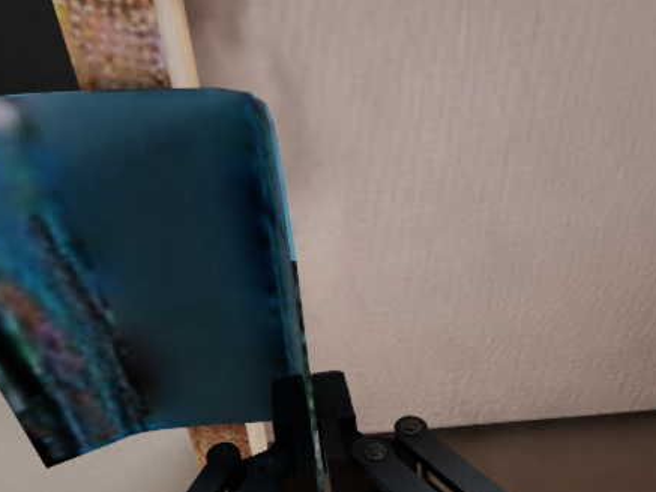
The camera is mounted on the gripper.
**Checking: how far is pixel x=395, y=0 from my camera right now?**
16.6 centimetres

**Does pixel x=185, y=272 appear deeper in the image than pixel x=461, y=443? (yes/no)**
no

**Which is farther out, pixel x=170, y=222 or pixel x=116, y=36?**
pixel x=170, y=222

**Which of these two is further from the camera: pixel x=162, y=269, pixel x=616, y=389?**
pixel x=616, y=389

